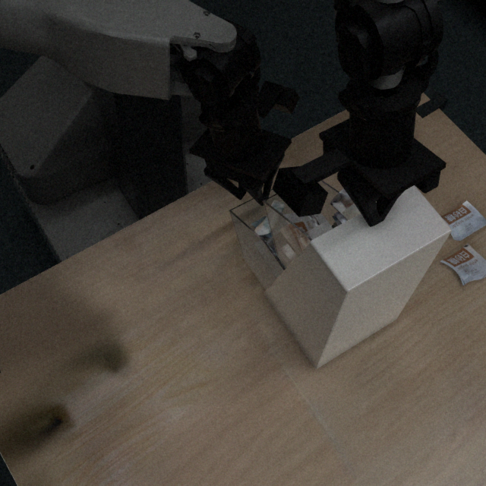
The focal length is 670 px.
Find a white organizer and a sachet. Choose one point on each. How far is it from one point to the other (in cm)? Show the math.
White organizer: at (339, 314), depth: about 69.7 cm
Sachet: at (468, 261), depth: about 95.4 cm
Offset across the image: about 20.6 cm
Depth offset = 95.4 - 69.7 = 25.7 cm
Total distance = sqrt(offset across the image^2 + depth offset^2) = sqrt(20.6^2 + 25.7^2) = 32.9 cm
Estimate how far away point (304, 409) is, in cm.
83.6
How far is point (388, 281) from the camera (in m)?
0.706
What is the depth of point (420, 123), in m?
1.078
